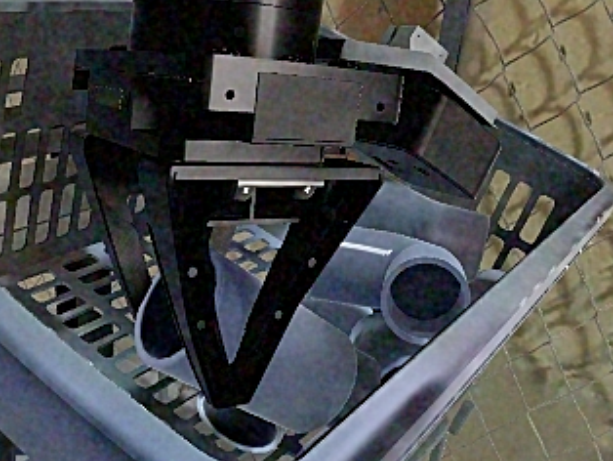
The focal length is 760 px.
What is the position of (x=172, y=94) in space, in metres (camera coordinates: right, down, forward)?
(-0.035, -0.035, 0.193)

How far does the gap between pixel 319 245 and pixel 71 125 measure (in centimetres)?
28.5

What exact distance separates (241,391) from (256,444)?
177 mm

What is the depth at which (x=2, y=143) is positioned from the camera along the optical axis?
1.440ft

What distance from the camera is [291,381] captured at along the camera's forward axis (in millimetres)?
244

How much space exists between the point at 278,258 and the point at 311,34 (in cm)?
6.6

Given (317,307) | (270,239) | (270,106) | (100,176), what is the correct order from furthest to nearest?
(270,239), (317,307), (100,176), (270,106)

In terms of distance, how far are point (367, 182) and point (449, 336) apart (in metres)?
0.054

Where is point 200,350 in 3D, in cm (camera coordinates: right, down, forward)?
(-3.0, 3.3, 21.2)

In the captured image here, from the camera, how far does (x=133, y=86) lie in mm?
195

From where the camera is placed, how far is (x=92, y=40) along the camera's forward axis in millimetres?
438

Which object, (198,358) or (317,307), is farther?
(317,307)

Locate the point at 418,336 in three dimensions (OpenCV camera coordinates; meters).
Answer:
(0.059, 0.056, 0.392)

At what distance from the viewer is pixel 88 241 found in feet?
1.707

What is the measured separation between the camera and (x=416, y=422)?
0.188 meters

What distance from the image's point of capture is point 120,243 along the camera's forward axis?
24.2 cm

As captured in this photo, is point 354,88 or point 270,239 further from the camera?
point 270,239

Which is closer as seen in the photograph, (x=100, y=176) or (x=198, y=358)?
(x=198, y=358)

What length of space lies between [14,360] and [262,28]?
0.105 meters

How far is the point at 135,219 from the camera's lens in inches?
21.93

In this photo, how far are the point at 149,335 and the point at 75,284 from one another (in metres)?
0.253

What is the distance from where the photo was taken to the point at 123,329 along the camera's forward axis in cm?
45.5

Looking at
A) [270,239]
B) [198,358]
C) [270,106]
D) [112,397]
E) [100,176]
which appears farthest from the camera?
[270,239]
